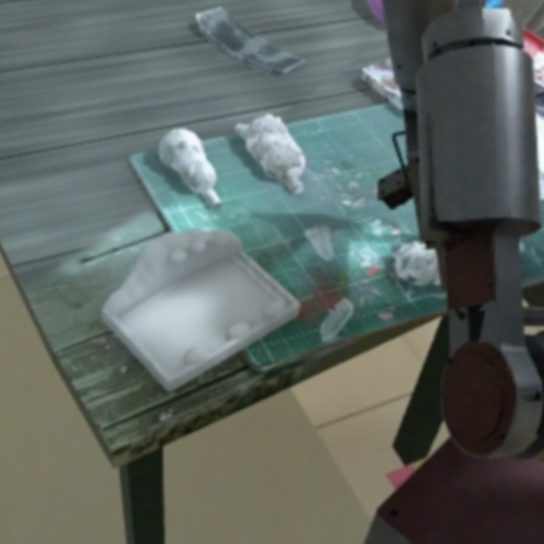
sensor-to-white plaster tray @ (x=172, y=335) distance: 0.65m
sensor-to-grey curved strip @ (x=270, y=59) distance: 0.99m
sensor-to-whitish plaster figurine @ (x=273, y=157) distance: 0.82m
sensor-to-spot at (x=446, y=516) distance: 1.05m
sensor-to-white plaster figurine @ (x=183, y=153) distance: 0.80m
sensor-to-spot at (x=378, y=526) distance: 1.05m
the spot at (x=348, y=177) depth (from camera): 0.85m
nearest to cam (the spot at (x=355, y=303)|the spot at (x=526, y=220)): the spot at (x=526, y=220)
